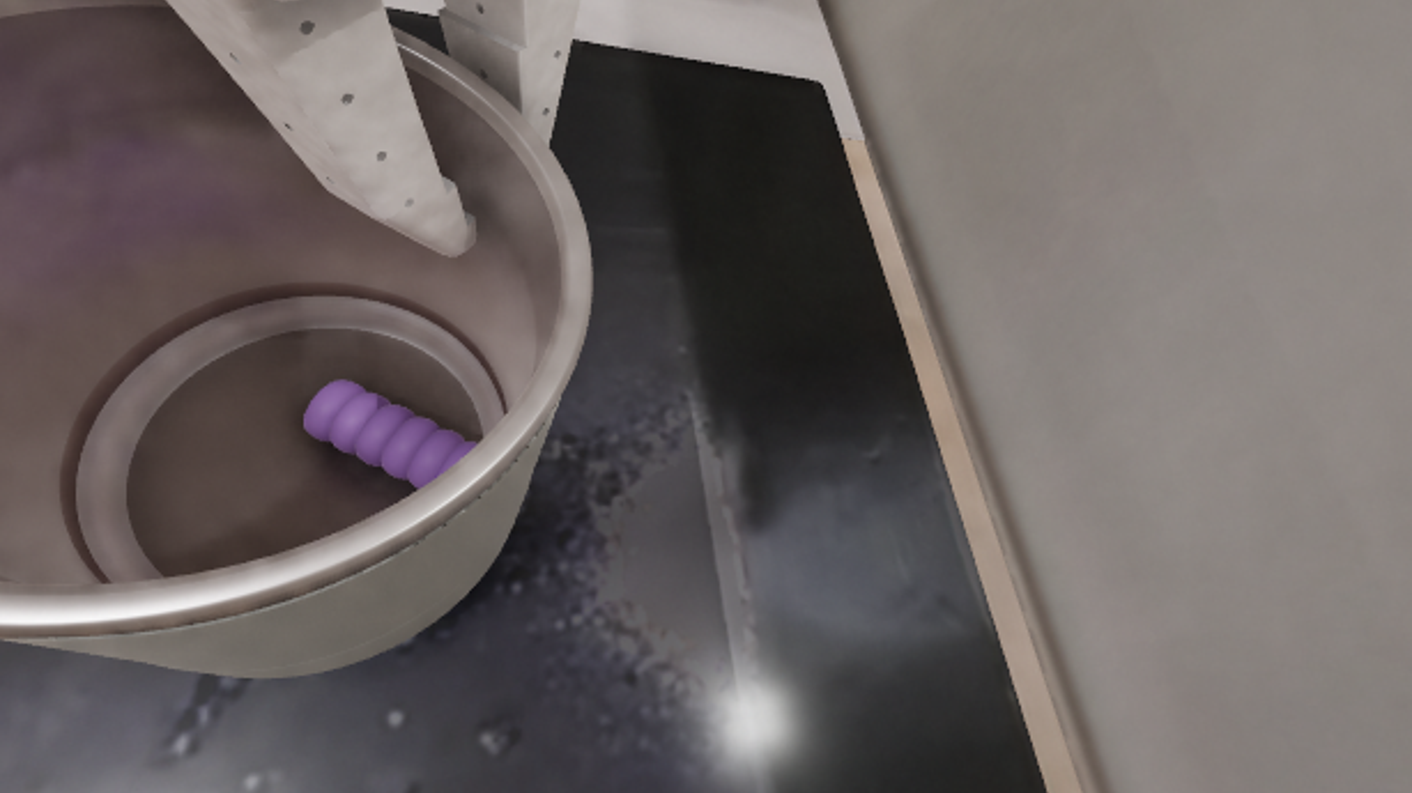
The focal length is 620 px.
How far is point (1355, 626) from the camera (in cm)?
15.3
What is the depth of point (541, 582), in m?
0.189
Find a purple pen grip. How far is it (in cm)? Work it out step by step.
Position in the image: (410, 437)
Edges: (372, 466), (402, 407)
Span in pixels = √((402 − 372)² + (466 − 407)²) = 66 px
Physical span ≈ 1.4 cm
Distance from the camera = focal length × physical span ÷ span in pixels = 620 × 1.4 ÷ 66 = 13.2 cm
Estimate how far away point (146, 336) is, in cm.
12.7
